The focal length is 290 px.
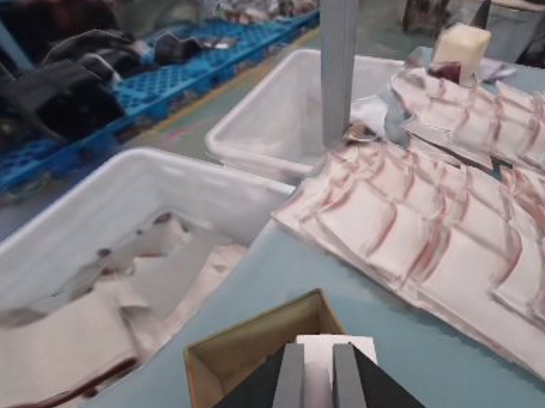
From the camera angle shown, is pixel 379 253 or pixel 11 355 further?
pixel 11 355

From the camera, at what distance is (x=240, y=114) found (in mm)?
1097

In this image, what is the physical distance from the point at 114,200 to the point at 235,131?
0.448 meters

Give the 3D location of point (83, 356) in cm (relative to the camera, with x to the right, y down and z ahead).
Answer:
(-43.1, 36.3, 76.1)

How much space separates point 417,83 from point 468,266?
1.904ft

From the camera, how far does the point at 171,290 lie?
904 mm

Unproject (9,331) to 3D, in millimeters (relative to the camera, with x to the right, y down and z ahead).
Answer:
(-593, 297, 777)

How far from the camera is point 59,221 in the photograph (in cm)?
86.5

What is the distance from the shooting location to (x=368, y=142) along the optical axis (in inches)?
22.78

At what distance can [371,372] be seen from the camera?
0.243ft

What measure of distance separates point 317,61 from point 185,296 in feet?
3.902

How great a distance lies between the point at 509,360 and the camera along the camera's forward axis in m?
0.293

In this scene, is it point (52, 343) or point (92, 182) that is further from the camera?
point (92, 182)

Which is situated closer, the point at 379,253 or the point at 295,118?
the point at 379,253

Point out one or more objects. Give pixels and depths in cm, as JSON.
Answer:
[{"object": "cream-yellow block", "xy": [466, 52], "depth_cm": 67.0}]

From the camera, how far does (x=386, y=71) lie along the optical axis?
1.270 meters

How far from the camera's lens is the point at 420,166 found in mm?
468

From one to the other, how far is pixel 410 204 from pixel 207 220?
0.799 metres
